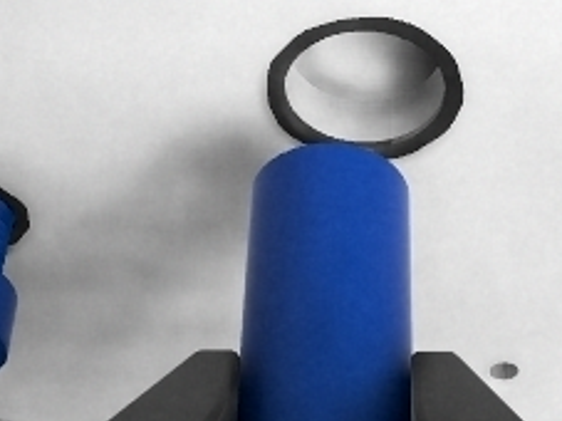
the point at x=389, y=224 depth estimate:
16.0 cm
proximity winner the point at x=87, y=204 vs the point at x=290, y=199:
the point at x=290, y=199
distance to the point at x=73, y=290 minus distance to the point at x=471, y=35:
3.4 cm
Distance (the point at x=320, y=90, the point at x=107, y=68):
2.5 cm
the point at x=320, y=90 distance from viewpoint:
18.9 cm
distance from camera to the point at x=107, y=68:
17.8 cm
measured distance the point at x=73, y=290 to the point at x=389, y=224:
5.9 cm
